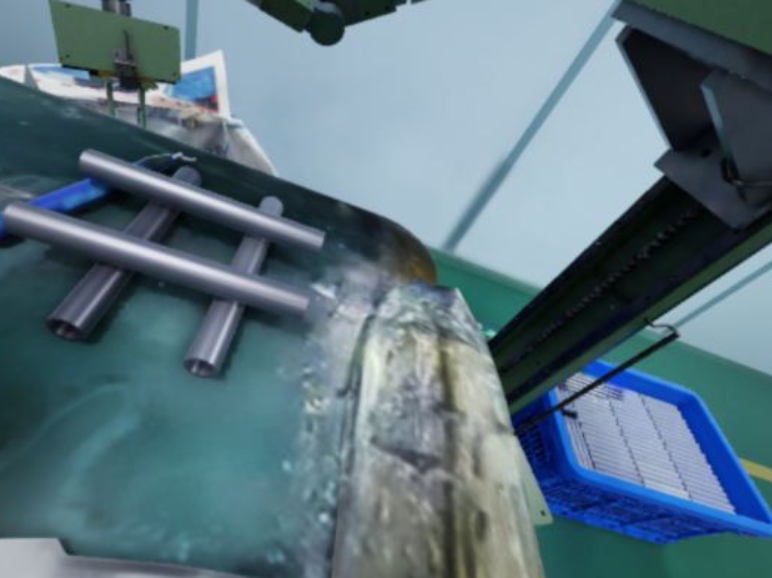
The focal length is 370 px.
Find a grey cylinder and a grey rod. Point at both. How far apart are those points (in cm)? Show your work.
Grey cylinder: pixel (216, 346), depth ≈ 17.1 cm
Grey rod: pixel (237, 284), depth ≈ 18.0 cm
Difference across the image ≈ 3.0 cm
Depth difference = 18.0 − 17.1 = 0.9 cm
Straight-line distance = √(difference across the image² + depth difference²) = √(3.0² + 0.9²) = 3.1 cm
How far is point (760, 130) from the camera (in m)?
0.336
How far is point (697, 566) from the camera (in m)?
1.144
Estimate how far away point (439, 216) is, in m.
1.656
